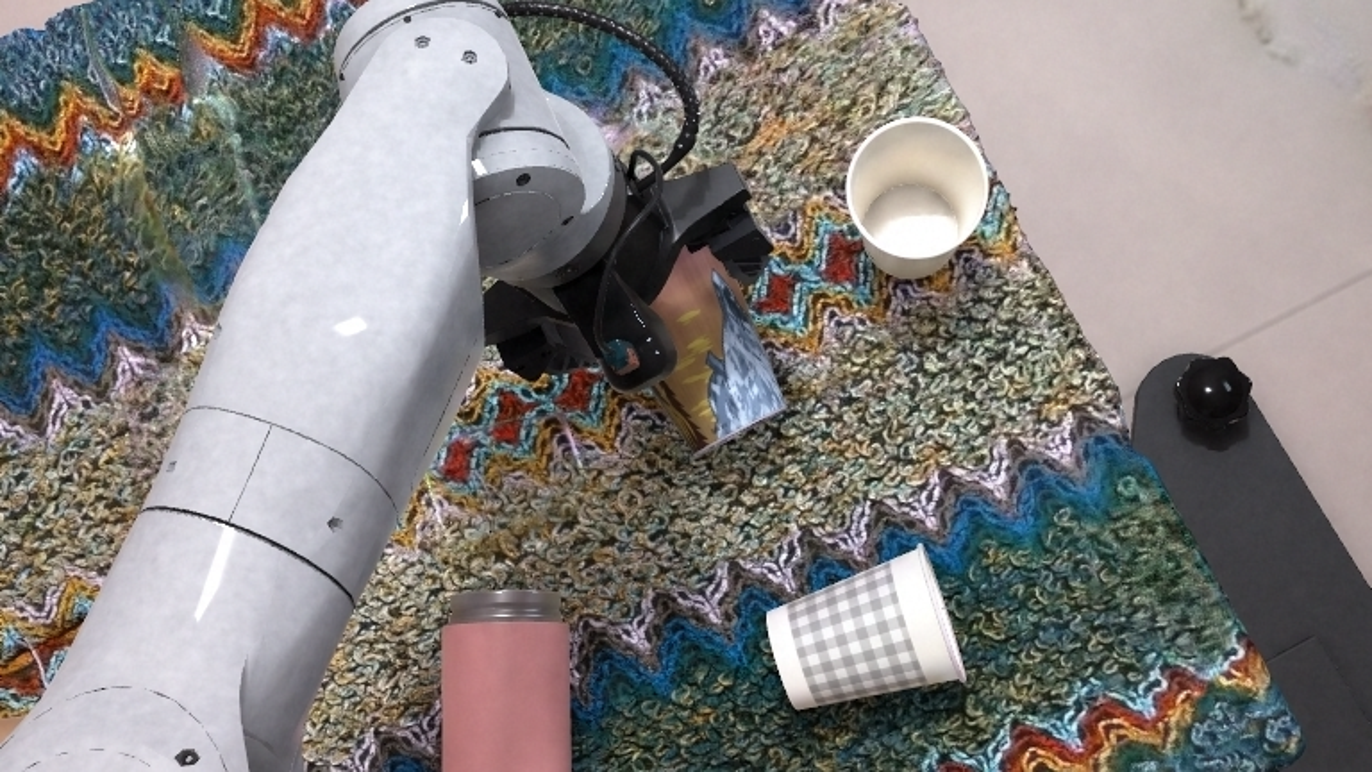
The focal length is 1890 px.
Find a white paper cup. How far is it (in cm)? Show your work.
Position in the image: (908, 231)
Edge pixels: (864, 247), (964, 134)
Apparent size = sqrt((964 - 864)^2 + (247 - 134)^2) = 151 px
True size: about 8.1 cm
Depth = focal length * true size / apparent size = 1890 * 8.1 / 151 = 101.4 cm
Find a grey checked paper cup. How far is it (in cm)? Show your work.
Position in the image: (844, 635)
Edge pixels: (842, 580), (880, 694)
Apparent size = sqrt((880 - 842)^2 + (694 - 580)^2) = 120 px
True size: about 6.0 cm
Depth = focal length * true size / apparent size = 1890 * 6.0 / 120 = 94.5 cm
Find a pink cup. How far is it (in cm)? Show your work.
Position in the image: (526, 640)
Edge pixels: (441, 680), (569, 680)
Apparent size = 569 - 441 = 128 px
True size: about 6.6 cm
Depth = focal length * true size / apparent size = 1890 * 6.6 / 128 = 97.5 cm
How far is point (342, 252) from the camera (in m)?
0.659
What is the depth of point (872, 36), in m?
1.073
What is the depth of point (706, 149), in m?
1.069
